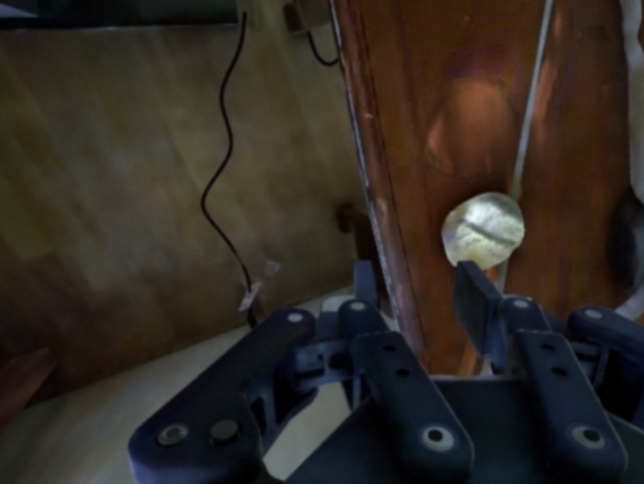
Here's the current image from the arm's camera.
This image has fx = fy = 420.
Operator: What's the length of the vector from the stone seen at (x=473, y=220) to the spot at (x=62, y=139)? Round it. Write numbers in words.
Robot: Seventy-two centimetres.
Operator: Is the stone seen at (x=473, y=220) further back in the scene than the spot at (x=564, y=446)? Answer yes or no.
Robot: Yes.
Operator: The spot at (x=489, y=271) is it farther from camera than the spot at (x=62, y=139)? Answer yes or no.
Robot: No.
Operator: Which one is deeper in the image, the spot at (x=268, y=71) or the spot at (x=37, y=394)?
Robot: The spot at (x=37, y=394).
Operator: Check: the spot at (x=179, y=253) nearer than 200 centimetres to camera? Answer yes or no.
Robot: Yes.
